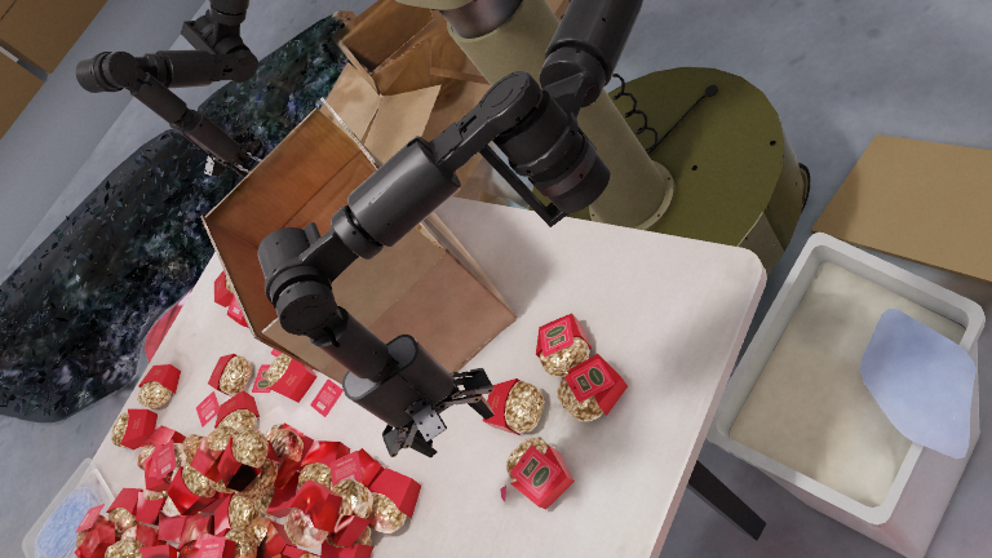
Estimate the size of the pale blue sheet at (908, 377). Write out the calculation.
Physical size ≈ 16.3 cm
Edges: (865, 352), (969, 412)
Size in the image = √((969 − 865)² + (412 − 352)²) = 120 px
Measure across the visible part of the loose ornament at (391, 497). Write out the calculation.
Physical size ≈ 8.9 cm
Edges: (380, 532), (400, 472)
Size in the image = √((400 − 380)² + (532 − 472)²) = 63 px
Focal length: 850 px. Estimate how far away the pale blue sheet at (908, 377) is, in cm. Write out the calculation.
Depth = focal length × physical size / size in the image = 850 × 16.3 / 120 = 115.5 cm
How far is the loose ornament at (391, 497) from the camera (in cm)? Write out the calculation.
Depth = focal length × physical size / size in the image = 850 × 8.9 / 63 = 120.1 cm
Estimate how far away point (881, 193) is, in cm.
188.9
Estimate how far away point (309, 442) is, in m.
1.434
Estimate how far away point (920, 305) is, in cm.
131.8
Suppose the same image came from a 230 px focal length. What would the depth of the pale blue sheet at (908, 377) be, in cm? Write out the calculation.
Depth = focal length × physical size / size in the image = 230 × 16.3 / 120 = 31.2 cm
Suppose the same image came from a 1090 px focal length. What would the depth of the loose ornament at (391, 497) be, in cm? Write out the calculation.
Depth = focal length × physical size / size in the image = 1090 × 8.9 / 63 = 154.0 cm
